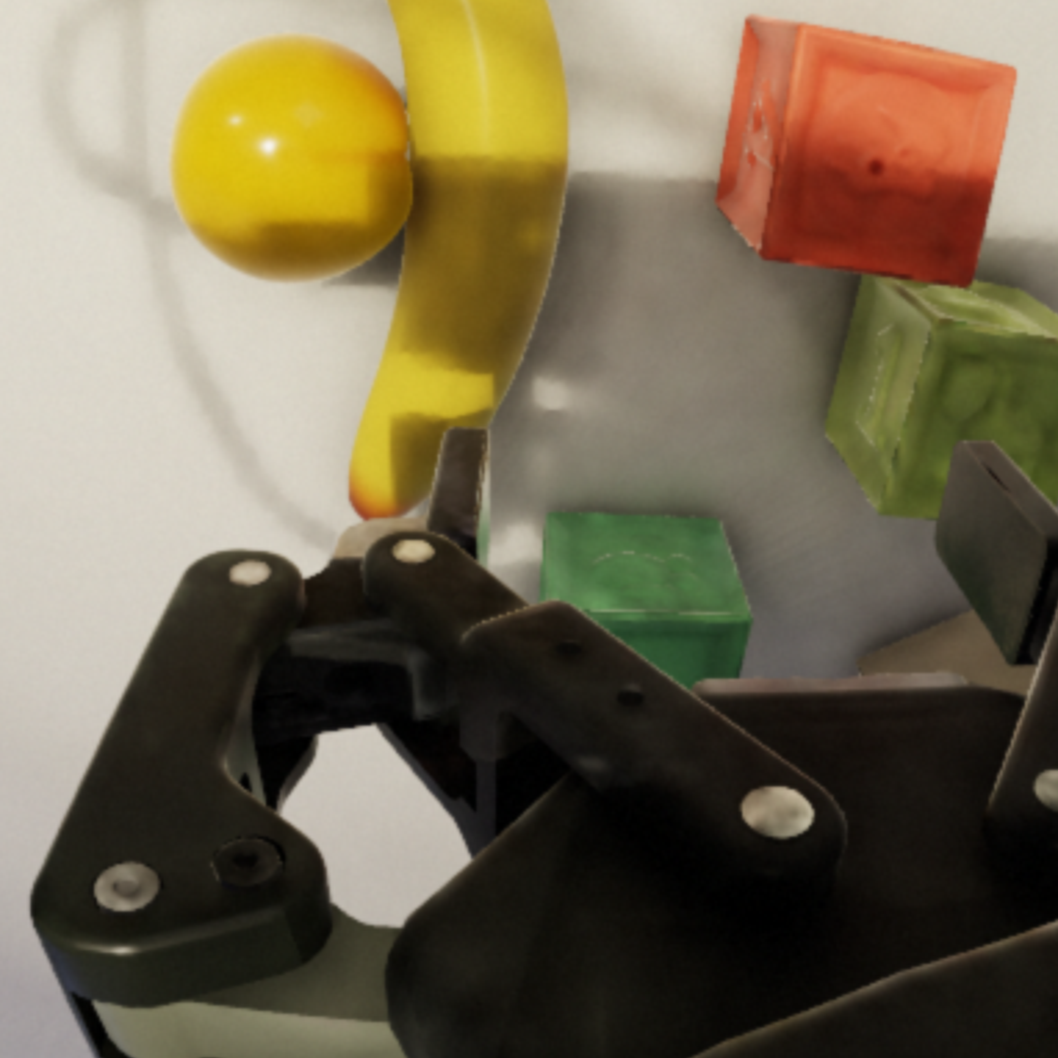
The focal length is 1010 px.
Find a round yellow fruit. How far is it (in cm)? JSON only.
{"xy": [256, 192], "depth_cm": 21.0}
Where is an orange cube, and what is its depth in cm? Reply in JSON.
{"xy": [843, 195], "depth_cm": 21.3}
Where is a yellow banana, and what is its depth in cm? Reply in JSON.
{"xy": [488, 103], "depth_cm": 21.7}
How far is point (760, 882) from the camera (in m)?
0.067
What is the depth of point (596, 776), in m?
0.081
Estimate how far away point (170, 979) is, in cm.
6.4
